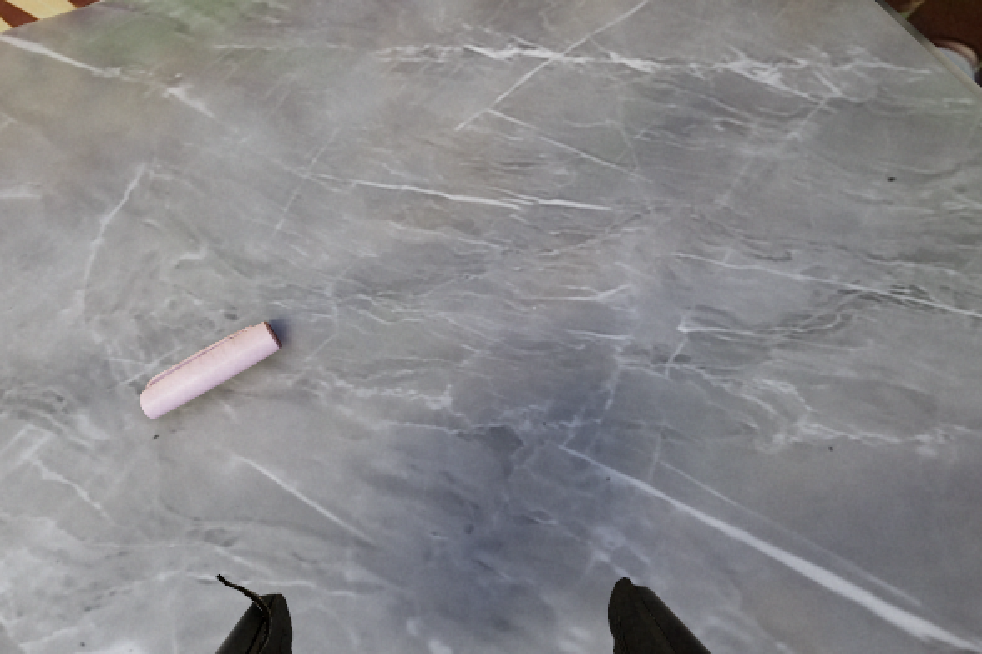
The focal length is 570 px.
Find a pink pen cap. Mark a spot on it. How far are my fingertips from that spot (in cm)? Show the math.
Where the fingertips would meet: at (451, 628), depth ~ 10.0 cm
Pink pen cap: at (172, 381), depth ~ 23.1 cm
Ahead = object depth - fingertip depth = 23.1 - 10.0 = 13.1 cm
Right of the fingertips ~ -10.6 cm
Down from the fingertips ~ -3.8 cm
Straight-line distance = sqrt(ahead**2 + right**2 + down**2) = sqrt(13.1**2 + (-10.6)**2 + (-3.8)**2) = 17.3 cm
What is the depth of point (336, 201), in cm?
27.9
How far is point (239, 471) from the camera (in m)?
0.226
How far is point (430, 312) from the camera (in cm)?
24.5
